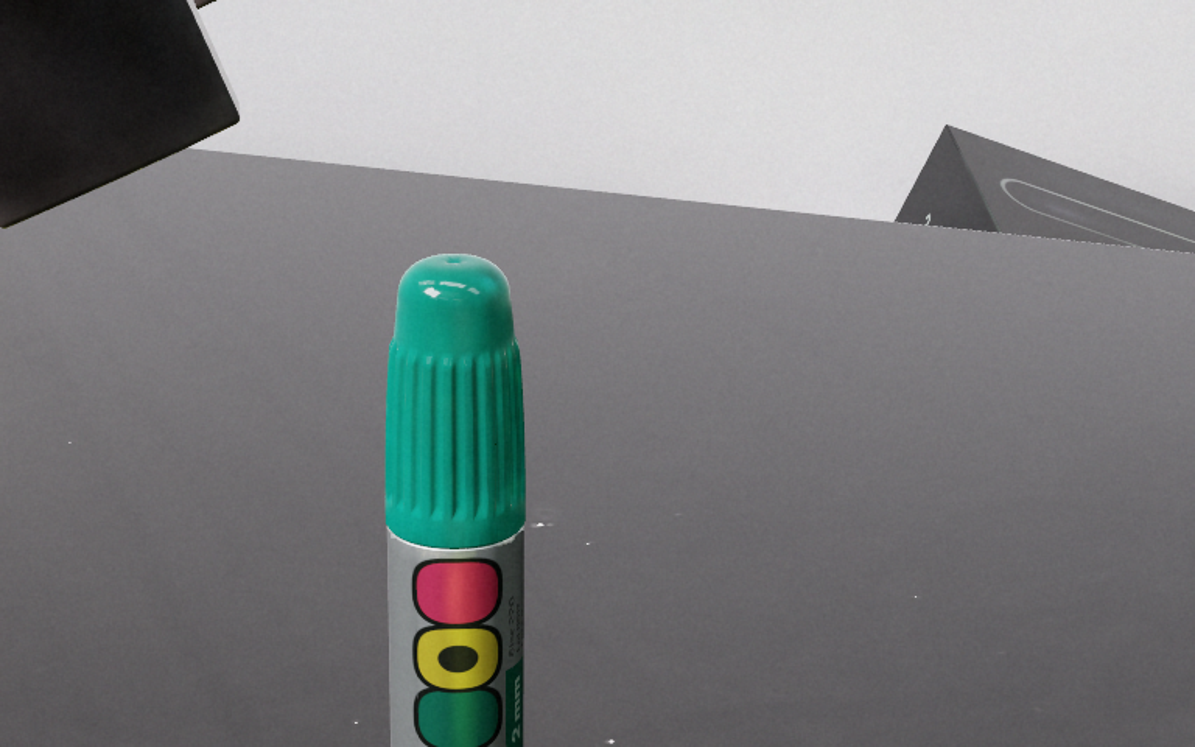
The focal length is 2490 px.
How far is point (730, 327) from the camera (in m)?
0.651
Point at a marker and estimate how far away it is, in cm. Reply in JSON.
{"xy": [462, 671], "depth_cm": 31.1}
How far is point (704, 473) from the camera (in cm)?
55.5
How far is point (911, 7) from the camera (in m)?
1.156
